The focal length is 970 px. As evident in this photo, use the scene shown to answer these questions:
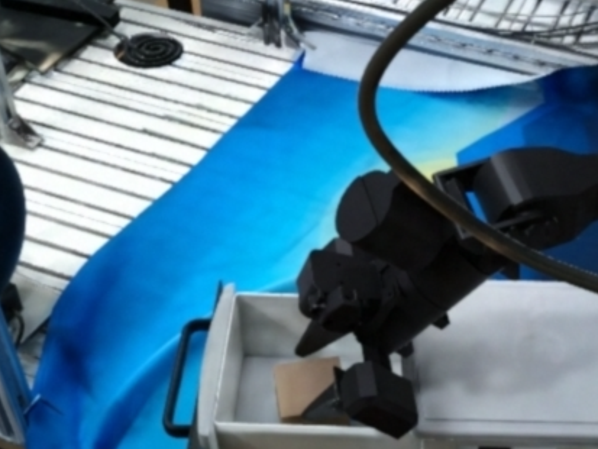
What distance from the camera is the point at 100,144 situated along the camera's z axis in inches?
53.90

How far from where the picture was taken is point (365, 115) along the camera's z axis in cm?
52.8

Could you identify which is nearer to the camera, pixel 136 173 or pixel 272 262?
pixel 272 262

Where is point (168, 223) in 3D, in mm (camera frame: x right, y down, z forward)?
(-160, 0, 1234)

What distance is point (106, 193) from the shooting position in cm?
129.1

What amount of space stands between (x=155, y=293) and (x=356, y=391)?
0.484 meters

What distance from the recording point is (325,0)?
1.501m

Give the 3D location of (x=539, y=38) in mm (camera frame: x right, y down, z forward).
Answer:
(350, -271, 1411)

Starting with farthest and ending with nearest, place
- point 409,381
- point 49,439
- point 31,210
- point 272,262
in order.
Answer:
point 31,210, point 272,262, point 49,439, point 409,381

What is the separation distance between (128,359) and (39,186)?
337 mm

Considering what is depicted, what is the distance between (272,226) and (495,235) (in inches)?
28.05

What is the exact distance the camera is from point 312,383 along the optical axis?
0.837 meters

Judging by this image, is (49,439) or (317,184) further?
(317,184)

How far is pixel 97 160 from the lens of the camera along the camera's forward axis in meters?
1.346

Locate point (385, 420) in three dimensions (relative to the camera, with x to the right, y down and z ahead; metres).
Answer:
(0.065, 0.148, 0.723)

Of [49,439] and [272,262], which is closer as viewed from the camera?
[49,439]

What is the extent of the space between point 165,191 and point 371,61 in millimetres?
805

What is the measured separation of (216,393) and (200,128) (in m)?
0.662

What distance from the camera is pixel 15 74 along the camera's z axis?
1.526 m

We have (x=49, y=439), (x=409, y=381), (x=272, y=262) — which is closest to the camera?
(x=409, y=381)

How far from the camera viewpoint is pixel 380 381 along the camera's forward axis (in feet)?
2.376

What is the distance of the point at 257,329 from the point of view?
91.0 centimetres

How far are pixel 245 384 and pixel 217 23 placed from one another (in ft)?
2.730
